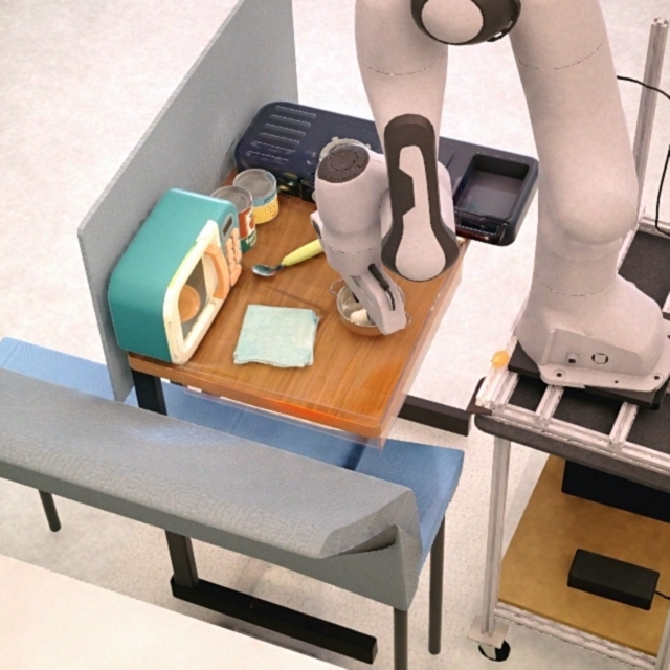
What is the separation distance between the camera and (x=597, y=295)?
6.574ft

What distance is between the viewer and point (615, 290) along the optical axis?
6.668 feet

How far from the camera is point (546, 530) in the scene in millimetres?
2564

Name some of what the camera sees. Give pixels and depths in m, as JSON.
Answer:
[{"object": "spoon", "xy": [297, 253], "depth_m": 2.274}, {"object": "light blue folded cloth", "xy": [287, 327], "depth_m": 2.185}]

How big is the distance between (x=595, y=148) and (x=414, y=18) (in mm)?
286

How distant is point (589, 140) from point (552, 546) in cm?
96.4

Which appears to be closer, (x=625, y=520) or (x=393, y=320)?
(x=393, y=320)

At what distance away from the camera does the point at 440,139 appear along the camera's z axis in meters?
2.39

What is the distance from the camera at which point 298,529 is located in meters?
1.76

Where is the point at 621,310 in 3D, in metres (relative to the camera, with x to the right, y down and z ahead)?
(0.386, -0.033, 2.032)

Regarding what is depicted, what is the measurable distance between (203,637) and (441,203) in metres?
0.62

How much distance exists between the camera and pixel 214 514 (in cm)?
177.5

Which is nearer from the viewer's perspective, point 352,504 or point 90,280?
point 352,504

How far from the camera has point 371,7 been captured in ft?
5.65

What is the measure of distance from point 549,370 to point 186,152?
63.0 centimetres

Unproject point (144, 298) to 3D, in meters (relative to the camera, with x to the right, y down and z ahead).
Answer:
(-0.258, -0.049, 2.052)

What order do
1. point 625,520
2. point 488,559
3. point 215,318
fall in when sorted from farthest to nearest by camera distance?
point 625,520 → point 488,559 → point 215,318

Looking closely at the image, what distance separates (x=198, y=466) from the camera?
191.2 cm
